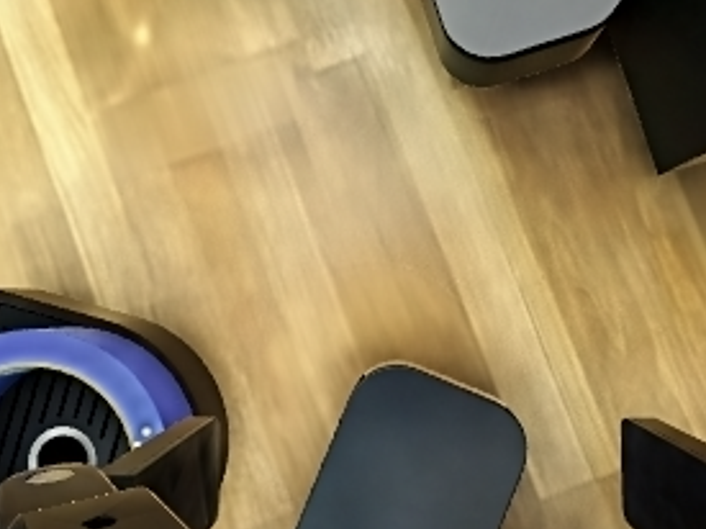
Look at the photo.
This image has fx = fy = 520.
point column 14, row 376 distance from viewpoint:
22.1 cm
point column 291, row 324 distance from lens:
24.9 cm
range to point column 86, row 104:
26.6 cm
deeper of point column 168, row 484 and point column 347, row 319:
point column 347, row 319
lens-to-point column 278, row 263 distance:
25.1 cm
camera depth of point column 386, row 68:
25.2 cm
